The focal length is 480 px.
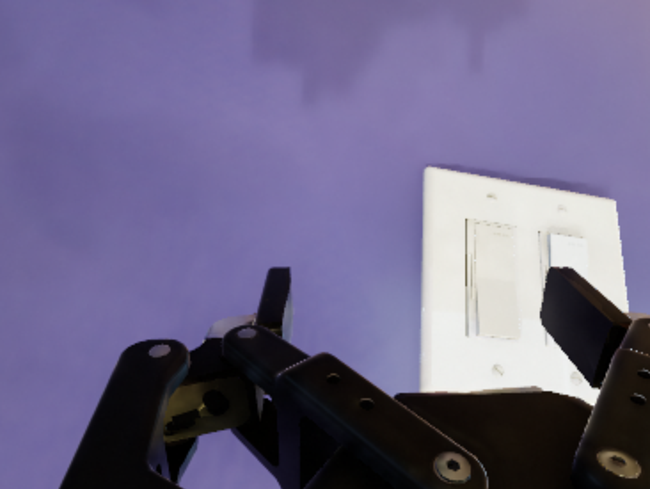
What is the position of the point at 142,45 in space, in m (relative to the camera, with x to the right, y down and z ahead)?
(-0.095, -0.105, 0.258)

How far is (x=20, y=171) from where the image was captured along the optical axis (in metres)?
0.23

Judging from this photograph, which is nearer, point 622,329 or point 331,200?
point 622,329

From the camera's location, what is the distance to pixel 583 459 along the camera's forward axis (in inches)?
2.83

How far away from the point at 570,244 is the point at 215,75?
22.0 centimetres

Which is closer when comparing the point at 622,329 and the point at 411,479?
the point at 411,479

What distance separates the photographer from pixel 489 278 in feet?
0.84

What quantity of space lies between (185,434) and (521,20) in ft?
1.12

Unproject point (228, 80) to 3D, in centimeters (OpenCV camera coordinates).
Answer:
(-5.2, -8.9, 26.3)

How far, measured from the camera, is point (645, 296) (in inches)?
11.09

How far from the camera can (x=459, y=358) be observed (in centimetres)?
24.0

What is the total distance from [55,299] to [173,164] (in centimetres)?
8.0

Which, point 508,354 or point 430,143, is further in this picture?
point 430,143

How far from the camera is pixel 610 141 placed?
313 millimetres

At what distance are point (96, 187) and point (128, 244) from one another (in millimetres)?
32

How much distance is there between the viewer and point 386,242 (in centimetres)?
25.5

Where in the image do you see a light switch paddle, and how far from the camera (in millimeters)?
(498, 265), 258 millimeters

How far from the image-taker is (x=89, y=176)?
23.2 centimetres
